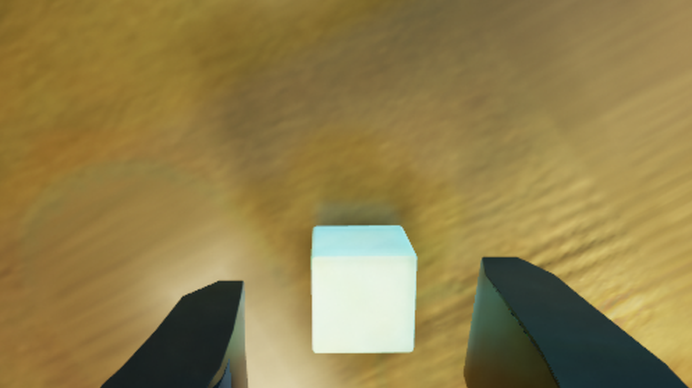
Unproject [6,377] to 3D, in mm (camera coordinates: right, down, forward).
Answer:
(-94, 51, 141)

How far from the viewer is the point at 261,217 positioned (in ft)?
0.441

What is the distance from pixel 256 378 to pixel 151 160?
66 mm

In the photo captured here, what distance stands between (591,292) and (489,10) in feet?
0.258

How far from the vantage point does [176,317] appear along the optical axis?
8.7cm

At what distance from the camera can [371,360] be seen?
0.145 metres

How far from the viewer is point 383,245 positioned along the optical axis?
0.393ft

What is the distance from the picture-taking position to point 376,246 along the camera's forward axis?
0.119m

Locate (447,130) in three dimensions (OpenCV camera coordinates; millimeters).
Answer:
(25, -16, 132)

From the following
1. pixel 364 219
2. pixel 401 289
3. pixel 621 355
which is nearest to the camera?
pixel 621 355

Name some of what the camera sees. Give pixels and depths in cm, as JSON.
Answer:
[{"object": "small cube", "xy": [365, 278], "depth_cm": 11.5}]

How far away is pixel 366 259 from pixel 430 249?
3.1cm

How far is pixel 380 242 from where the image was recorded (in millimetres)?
122

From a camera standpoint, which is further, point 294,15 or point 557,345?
point 294,15

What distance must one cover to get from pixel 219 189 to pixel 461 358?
0.263ft

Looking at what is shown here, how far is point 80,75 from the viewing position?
0.124m

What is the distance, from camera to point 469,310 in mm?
143
